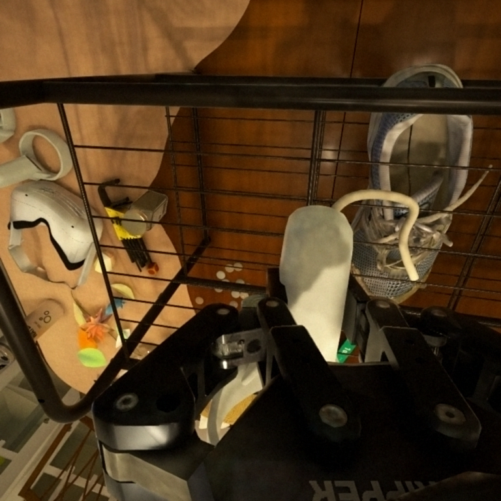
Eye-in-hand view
(1) Forward gap along the gripper's pointing direction between gripper tips and the trainer at (421,229)? Roughly is fine. Reply in plain English.
Solution: 11 cm.
(2) Is the trainer at (421,229) right of the gripper or left of it? Reply in plain English.
Solution: Right, no doubt.
(3) Lining up with the black metal rack at (406,101) — what's the left/right and up/down move for the gripper? Roughly is fine. Reply in plain English.
Solution: That's 6 cm to the right and 9 cm up.
(4) What depth would a depth sensor at the camera report for the black metal rack at (406,101)? Roughly is fine. Reply in plain English.
Solution: Close to 19 cm.
